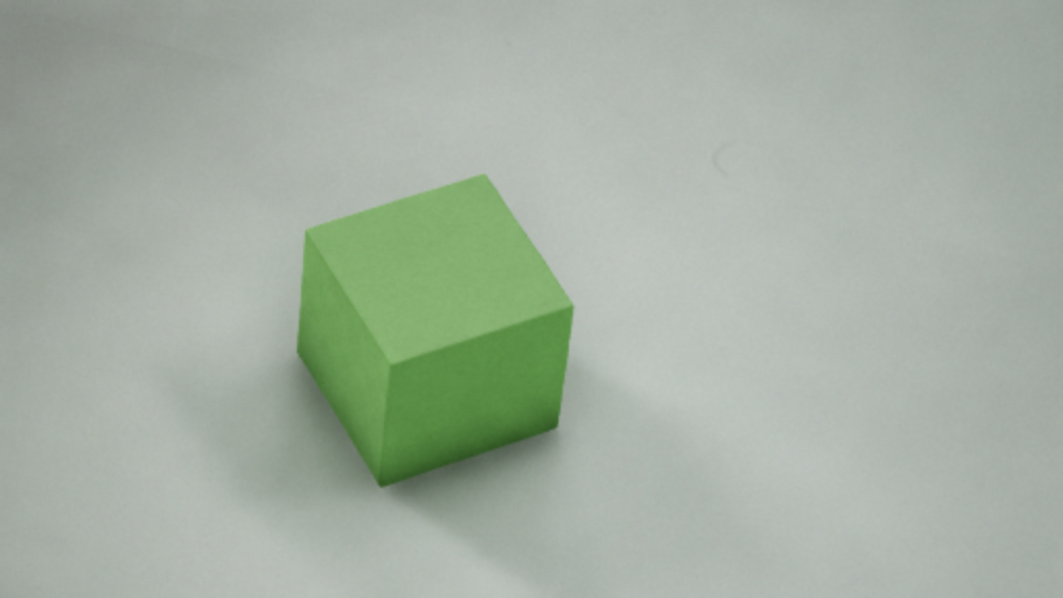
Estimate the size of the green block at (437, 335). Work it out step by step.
Physical size ~ 4.6 cm
Edge pixels: (392, 201), (478, 454)
Size in the image = sqrt((478 - 392)**2 + (454 - 201)**2) = 267 px
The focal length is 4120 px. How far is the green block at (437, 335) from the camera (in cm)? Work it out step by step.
Depth = focal length * physical size / size in the image = 4120 * 4.6 / 267 = 71.0 cm
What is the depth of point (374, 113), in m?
0.77
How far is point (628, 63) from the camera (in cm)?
78.3
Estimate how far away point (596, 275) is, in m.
0.74
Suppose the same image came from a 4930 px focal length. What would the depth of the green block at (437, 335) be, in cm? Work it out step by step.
Depth = focal length * physical size / size in the image = 4930 * 4.6 / 267 = 84.9 cm
